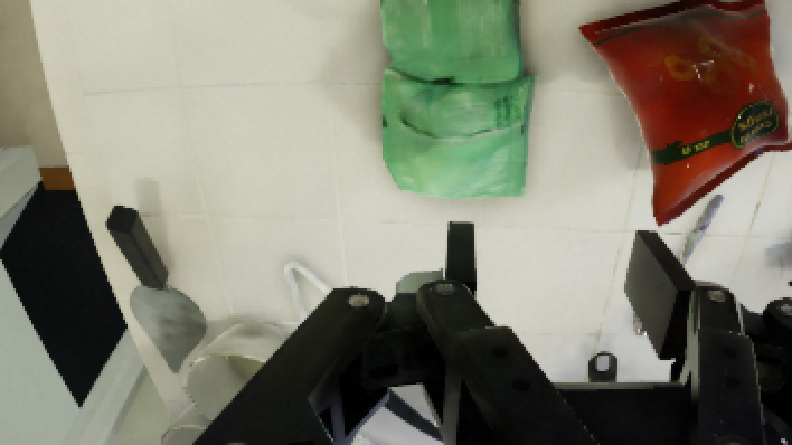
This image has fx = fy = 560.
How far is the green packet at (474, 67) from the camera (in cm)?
35.1
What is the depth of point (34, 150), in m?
1.386
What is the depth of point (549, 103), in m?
0.369
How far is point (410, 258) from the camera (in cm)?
44.5
